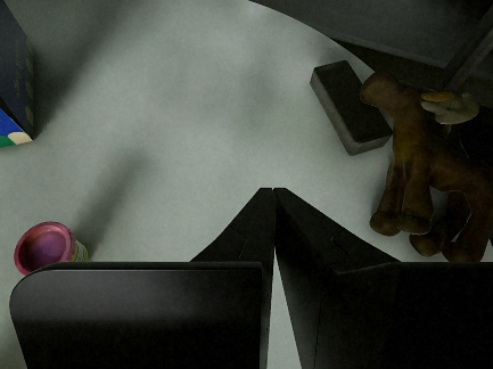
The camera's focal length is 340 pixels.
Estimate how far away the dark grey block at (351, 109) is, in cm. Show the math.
True size ~ 12.8 cm
Edges: (326, 64), (374, 149)
Size in the image = sqrt((374 - 326)**2 + (149 - 64)**2) = 98 px
Depth = focal length * true size / size in the image = 340 * 12.8 / 98 = 44.4 cm
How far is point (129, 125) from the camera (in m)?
0.431
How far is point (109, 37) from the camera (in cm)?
50.9
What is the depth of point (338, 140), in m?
0.423
